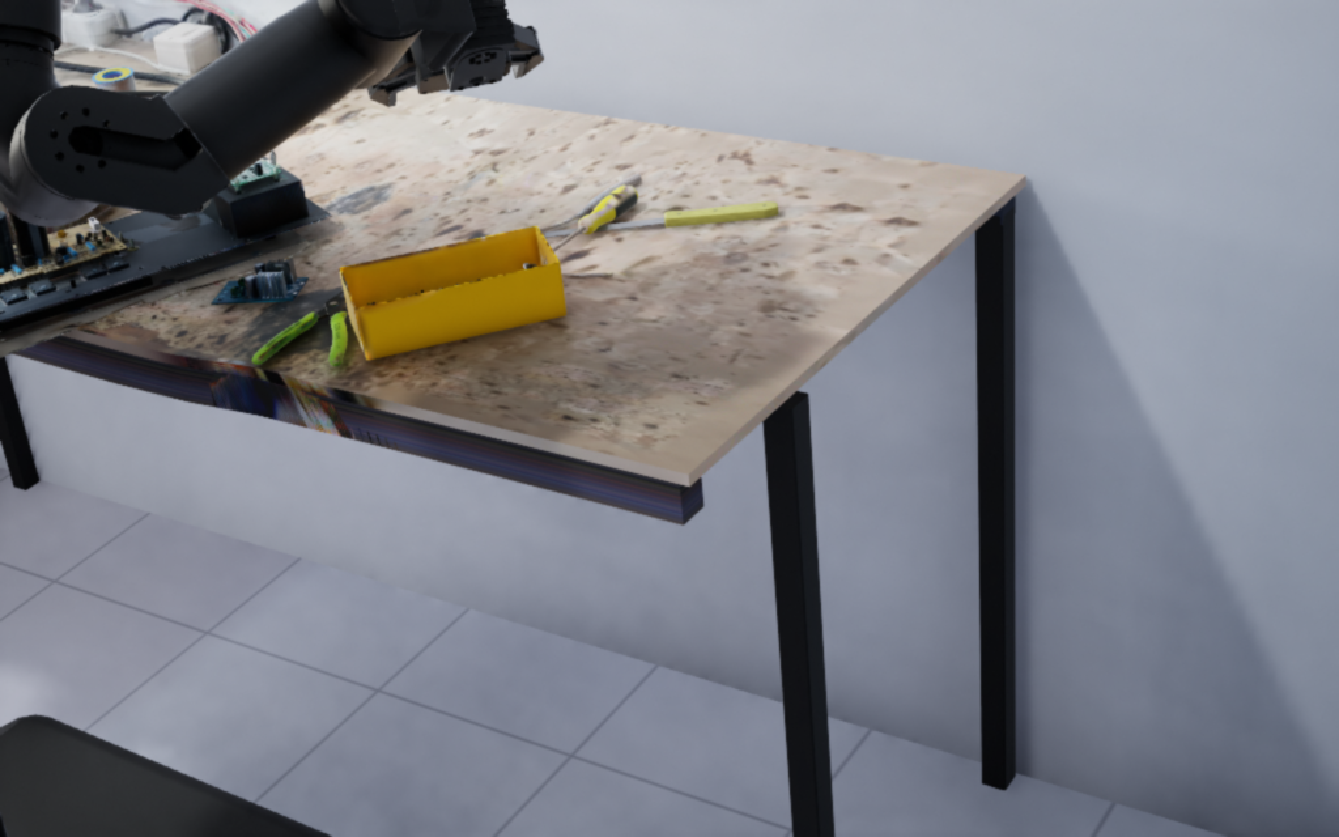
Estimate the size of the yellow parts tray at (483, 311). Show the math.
True size ≈ 18.7 cm
Opposite edges: (349, 315), (560, 268)
Size in the image = √((560 − 349)² + (315 − 268)²) = 216 px
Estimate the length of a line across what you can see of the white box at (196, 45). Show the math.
True size ≈ 7.5 cm
Opposite edges: (157, 53), (218, 41)
Size in the image = √((218 − 157)² + (53 − 41)²) = 62 px
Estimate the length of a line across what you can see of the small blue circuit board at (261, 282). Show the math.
True size ≈ 8.0 cm
Opposite edges: (225, 286), (308, 277)
Size in the image = √((308 − 225)² + (286 − 277)²) = 83 px
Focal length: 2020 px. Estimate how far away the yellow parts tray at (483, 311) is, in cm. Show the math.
Depth = focal length × true size ÷ size in the image = 2020 × 18.7 ÷ 216 = 174.9 cm
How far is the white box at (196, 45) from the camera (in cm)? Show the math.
Depth = focal length × true size ÷ size in the image = 2020 × 7.5 ÷ 62 = 244.4 cm
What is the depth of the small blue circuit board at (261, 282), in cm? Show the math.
Depth = focal length × true size ÷ size in the image = 2020 × 8.0 ÷ 83 = 194.7 cm
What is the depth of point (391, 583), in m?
2.814
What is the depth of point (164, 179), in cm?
136.1
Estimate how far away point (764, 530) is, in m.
2.371
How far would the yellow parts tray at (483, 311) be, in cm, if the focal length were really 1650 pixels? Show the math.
Depth = focal length × true size ÷ size in the image = 1650 × 18.7 ÷ 216 = 142.8 cm
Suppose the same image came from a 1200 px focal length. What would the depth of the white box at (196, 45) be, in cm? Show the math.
Depth = focal length × true size ÷ size in the image = 1200 × 7.5 ÷ 62 = 145.2 cm
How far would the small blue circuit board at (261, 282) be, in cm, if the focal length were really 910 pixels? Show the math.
Depth = focal length × true size ÷ size in the image = 910 × 8.0 ÷ 83 = 87.7 cm
